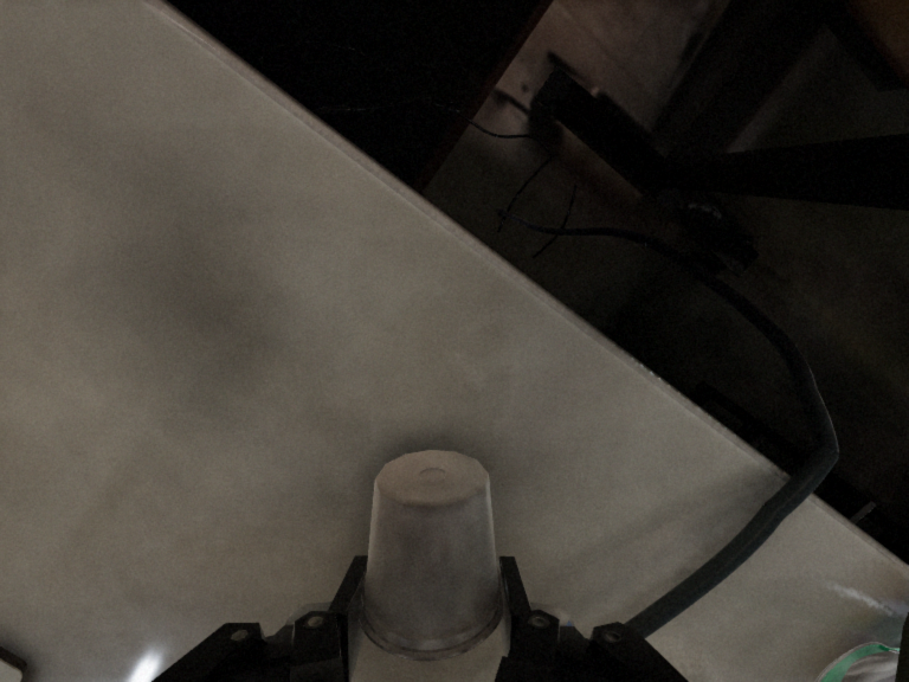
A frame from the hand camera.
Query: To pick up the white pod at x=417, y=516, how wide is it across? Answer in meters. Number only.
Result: 0.040
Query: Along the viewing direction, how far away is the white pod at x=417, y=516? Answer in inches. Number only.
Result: 4.9
